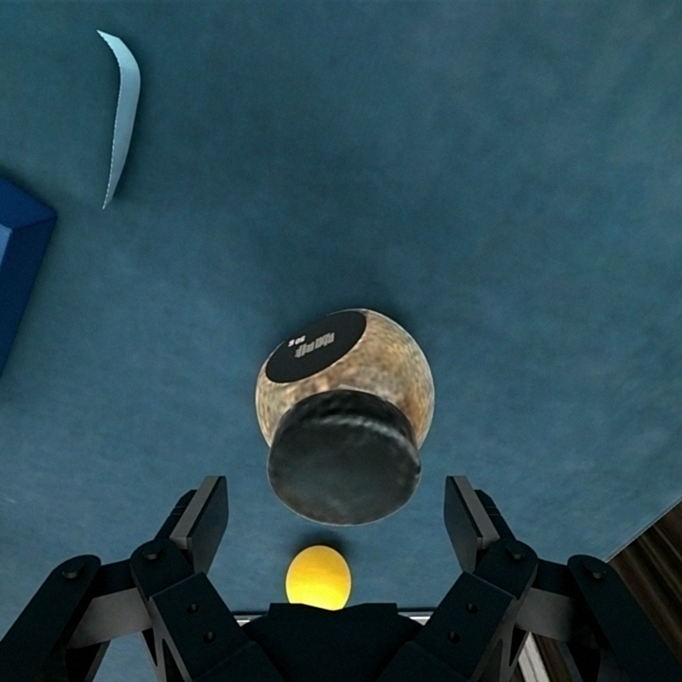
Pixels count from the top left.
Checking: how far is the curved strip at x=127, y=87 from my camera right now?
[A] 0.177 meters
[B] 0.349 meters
A
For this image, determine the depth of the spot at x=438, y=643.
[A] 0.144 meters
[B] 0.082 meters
B
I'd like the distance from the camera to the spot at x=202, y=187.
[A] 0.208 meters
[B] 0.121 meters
A
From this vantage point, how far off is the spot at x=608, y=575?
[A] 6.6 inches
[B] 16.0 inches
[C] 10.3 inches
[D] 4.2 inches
D
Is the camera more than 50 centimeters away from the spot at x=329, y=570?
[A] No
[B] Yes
A
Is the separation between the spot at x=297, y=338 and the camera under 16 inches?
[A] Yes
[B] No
A
